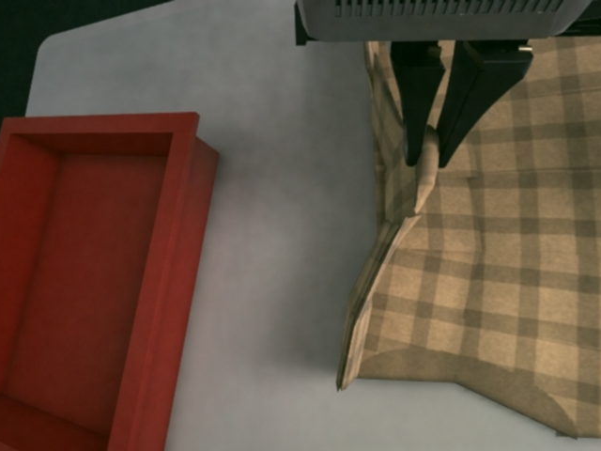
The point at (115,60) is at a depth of 507 millimeters.
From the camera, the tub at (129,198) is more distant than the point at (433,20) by 338 millimeters.
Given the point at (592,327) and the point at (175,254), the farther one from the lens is the point at (175,254).
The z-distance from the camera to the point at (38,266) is 471 millimeters.
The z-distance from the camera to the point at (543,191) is 303 millimeters.
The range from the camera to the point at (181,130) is 346 millimeters.
